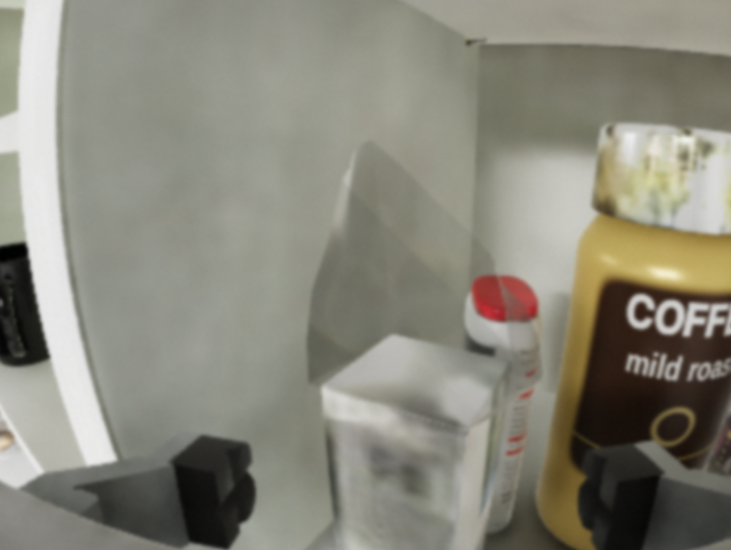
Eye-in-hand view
the jar at pixel 681,361 camera distance	0.128 m
the spot at 91,176 camera distance	0.090 m
the spot at 591,1 camera distance	0.152 m
the spot at 448,548 camera distance	0.110 m
the spot at 643,393 camera distance	0.138 m
